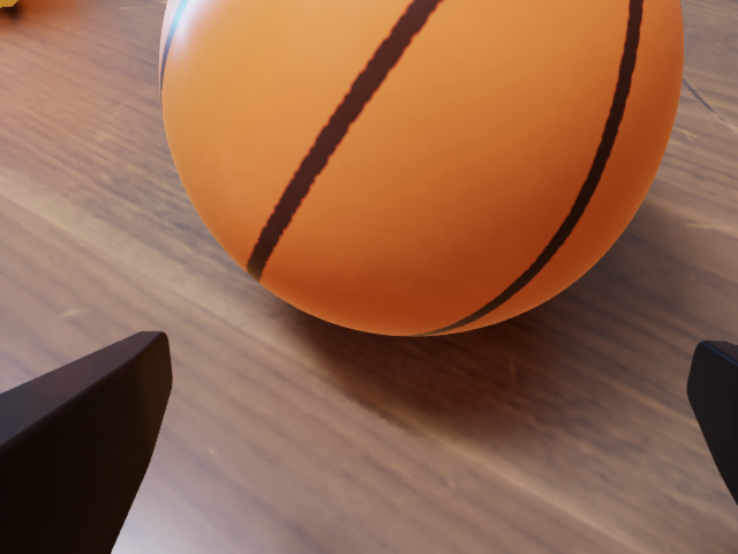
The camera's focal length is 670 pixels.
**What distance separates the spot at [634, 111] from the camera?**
Its depth is about 4.7 inches.

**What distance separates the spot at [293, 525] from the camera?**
Its depth is about 6.1 inches.

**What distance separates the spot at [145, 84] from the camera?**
Its depth is about 10.1 inches.

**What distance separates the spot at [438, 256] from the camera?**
Its depth is about 4.8 inches.

